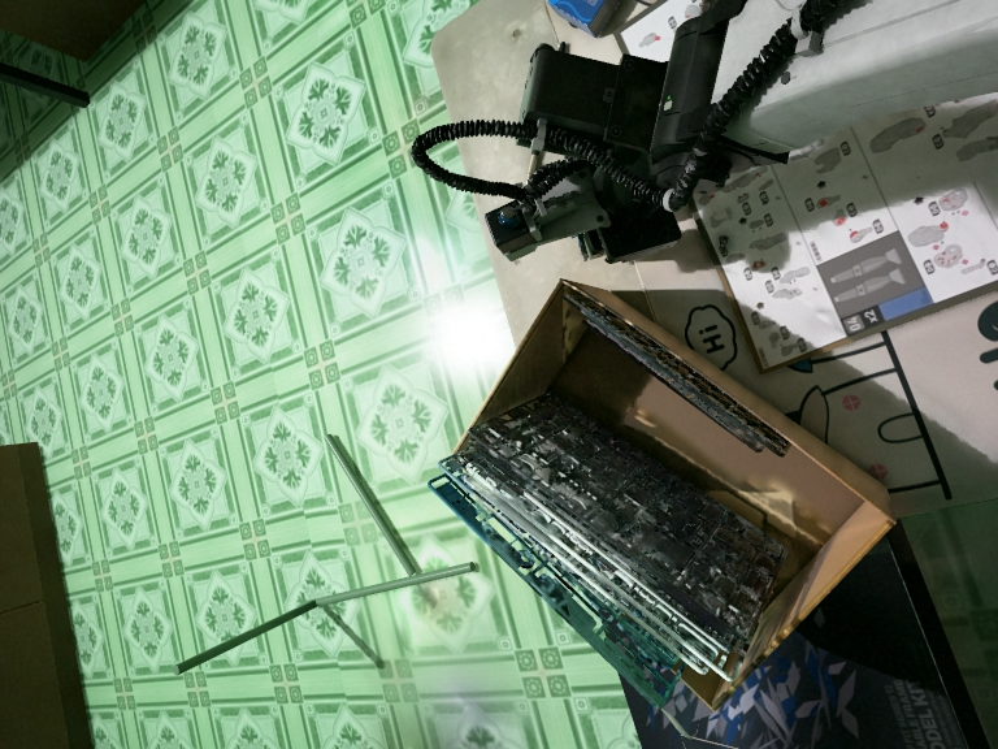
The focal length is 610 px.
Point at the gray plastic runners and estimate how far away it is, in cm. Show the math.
Pixel: (763, 562)
Edge pixels: (514, 407), (767, 597)
Apparent size = sqrt((767 - 514)^2 + (597 - 407)^2) = 316 px
Actual size: about 26.2 cm
Distance = focal length * actual size / apparent size = 610 * 26.2 / 316 = 50.6 cm
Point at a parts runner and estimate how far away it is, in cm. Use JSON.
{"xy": [554, 592], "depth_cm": 46.9}
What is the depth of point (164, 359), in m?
1.420
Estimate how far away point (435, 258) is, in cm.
104.3
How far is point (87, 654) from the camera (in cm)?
161.8
